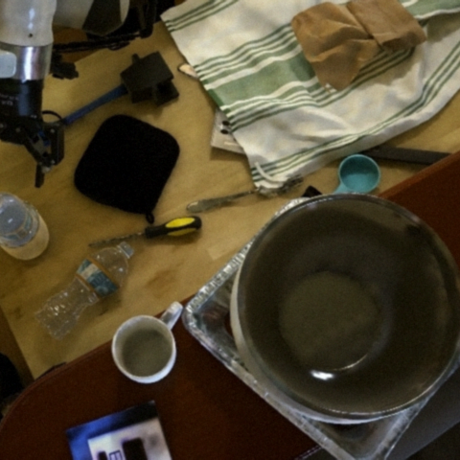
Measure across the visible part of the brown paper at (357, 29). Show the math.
Actual size: about 20.4 cm
Edges: (306, 59), (401, 4)
Apparent size = sqrt((401 - 306)^2 + (59 - 4)^2) = 110 px
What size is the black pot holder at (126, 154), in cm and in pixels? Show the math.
Actual size: about 17.0 cm
Edges: (110, 205), (144, 121)
Apparent size = sqrt((144 - 110)^2 + (205 - 121)^2) = 91 px
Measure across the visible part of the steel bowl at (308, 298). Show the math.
Actual size: about 25.8 cm
Edges: (352, 192), (352, 419)
Apparent size = 419 - 192 = 227 px
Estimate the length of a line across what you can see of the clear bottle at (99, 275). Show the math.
Actual size: about 19.3 cm
Edges: (46, 329), (129, 246)
Apparent size = sqrt((129 - 46)^2 + (329 - 246)^2) = 117 px
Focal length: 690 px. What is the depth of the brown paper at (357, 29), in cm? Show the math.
Distance = focal length * actual size / apparent size = 690 * 20.4 / 110 = 128.0 cm
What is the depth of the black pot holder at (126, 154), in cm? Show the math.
Distance = focal length * actual size / apparent size = 690 * 17.0 / 91 = 128.9 cm
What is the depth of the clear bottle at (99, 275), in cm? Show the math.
Distance = focal length * actual size / apparent size = 690 * 19.3 / 117 = 113.8 cm
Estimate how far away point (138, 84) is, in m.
1.240
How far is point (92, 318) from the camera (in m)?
1.169
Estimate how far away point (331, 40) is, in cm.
126.2
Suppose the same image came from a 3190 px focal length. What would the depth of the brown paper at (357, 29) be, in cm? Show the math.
Distance = focal length * actual size / apparent size = 3190 * 20.4 / 110 = 591.6 cm
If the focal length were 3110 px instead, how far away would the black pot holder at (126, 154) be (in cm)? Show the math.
Distance = focal length * actual size / apparent size = 3110 * 17.0 / 91 = 581.0 cm
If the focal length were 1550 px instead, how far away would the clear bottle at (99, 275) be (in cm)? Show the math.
Distance = focal length * actual size / apparent size = 1550 * 19.3 / 117 = 255.7 cm
